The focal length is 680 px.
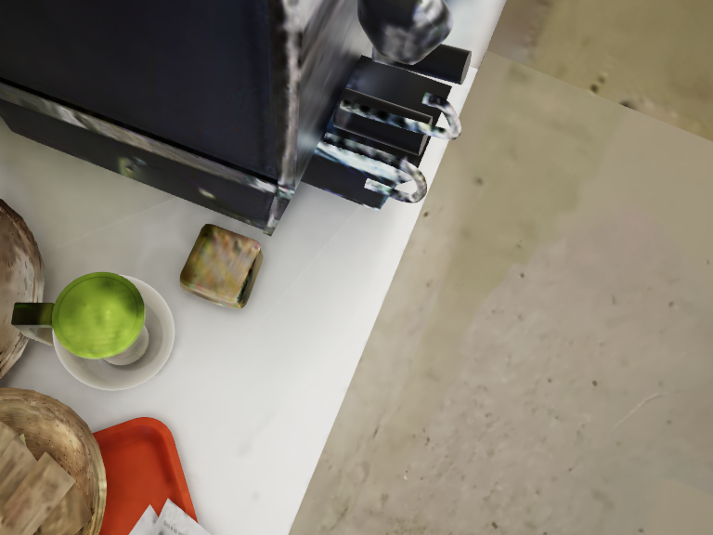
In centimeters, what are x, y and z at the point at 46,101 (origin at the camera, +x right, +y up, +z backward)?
(-30.9, 16.6, -68.4)

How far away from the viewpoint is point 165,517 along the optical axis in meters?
0.675

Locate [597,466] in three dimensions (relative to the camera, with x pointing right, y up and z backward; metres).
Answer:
(0.584, -0.483, -1.660)

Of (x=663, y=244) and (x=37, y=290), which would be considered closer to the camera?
(x=37, y=290)

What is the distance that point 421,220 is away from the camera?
1.829m

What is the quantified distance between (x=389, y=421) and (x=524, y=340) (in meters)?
0.407

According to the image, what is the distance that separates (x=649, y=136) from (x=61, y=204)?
67.91 inches

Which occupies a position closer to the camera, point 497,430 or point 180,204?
point 180,204

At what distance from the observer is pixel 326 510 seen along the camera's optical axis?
1561 mm

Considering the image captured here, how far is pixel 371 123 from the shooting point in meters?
0.663

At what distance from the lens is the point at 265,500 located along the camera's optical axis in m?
0.709

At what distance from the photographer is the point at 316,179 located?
0.758 meters

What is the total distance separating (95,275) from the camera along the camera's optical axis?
2.145ft

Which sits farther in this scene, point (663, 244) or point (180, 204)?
point (663, 244)

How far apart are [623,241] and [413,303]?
619 millimetres

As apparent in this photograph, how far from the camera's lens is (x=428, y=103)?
1.911 ft

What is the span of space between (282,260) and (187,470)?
0.827 ft
